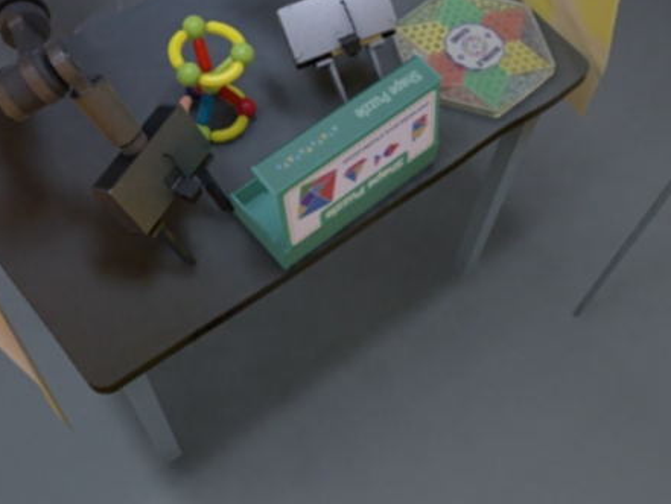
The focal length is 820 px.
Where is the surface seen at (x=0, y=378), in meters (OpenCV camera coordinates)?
(-0.759, 0.286, 1.885)

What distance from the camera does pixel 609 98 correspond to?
2.361 metres

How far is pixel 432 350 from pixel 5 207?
106.5cm

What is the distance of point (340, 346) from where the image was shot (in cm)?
196.0

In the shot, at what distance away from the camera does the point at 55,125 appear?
1.323 metres

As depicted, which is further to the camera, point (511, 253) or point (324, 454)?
point (511, 253)

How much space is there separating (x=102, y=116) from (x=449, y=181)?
1.302 meters

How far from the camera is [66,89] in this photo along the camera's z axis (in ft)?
3.328

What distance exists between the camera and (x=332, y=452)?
1.838 m

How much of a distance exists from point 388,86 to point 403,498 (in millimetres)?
1006

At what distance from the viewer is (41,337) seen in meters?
1.936

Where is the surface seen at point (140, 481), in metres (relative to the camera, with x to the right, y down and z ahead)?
(-0.421, 0.497, 1.789)

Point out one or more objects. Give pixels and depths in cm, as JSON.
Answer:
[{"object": "green puzzle box", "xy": [338, 151], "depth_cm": 110.4}, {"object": "yellow curved stick", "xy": [225, 78], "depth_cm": 118.4}]

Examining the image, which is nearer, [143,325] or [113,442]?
[143,325]

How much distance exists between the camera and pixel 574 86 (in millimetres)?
1430

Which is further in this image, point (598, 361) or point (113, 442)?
point (598, 361)

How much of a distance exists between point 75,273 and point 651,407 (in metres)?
1.375

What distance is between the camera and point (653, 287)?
2.075 meters
